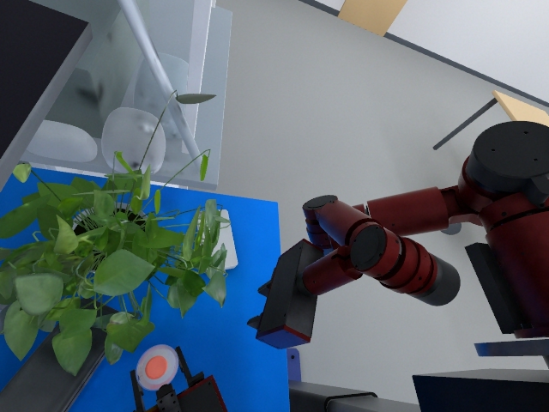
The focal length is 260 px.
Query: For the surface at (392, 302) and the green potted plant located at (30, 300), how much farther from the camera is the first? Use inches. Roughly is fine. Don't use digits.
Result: Fifty-seven inches
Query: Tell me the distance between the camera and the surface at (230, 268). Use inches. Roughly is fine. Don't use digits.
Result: Twenty-nine inches
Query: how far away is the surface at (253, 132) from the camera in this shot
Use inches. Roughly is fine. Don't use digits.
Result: Eighty-five inches
